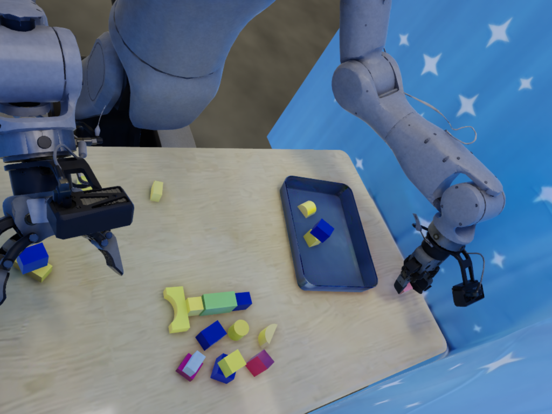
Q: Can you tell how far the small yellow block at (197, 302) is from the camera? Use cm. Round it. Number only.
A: 77
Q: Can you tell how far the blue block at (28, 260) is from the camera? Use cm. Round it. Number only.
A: 66
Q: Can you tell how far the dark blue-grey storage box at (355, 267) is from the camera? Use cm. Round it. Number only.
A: 101
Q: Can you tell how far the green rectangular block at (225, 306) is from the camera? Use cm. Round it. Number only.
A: 78
